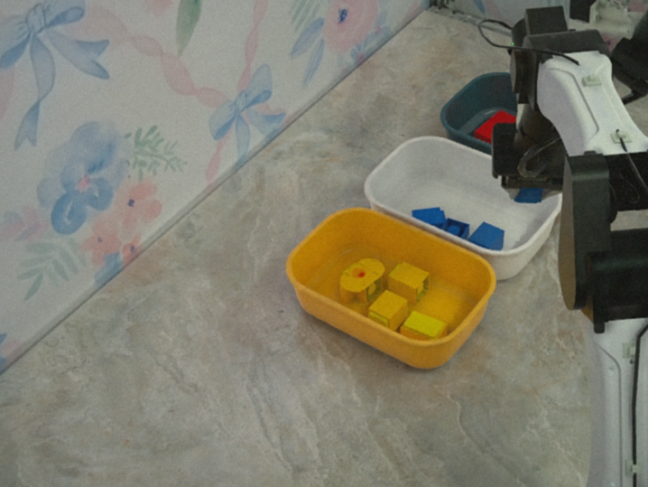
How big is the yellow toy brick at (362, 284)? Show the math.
Real size ≈ 6.1 cm
Edges: (362, 259), (362, 306)
Apparent size = 306 - 259 = 47 px
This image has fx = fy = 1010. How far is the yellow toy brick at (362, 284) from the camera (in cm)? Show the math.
Distance from the camera = focal length * real size / apparent size = 1010 * 6.1 / 47 = 131.1 cm
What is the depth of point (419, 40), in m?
1.687
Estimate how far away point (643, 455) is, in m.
0.834
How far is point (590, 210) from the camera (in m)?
0.776
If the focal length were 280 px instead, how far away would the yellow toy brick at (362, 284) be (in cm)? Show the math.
Distance from the camera = focal length * real size / apparent size = 280 * 6.1 / 47 = 36.3 cm
